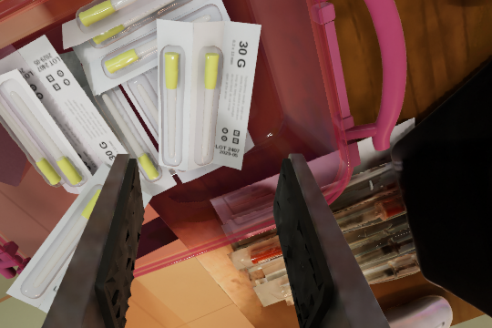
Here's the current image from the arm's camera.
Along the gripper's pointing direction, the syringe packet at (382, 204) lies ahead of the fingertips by 8.3 cm.
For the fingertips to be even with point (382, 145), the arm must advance 4.0 cm.
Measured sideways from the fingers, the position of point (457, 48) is 15.5 cm right.
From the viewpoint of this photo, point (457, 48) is 20.3 cm away.
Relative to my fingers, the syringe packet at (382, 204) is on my right.
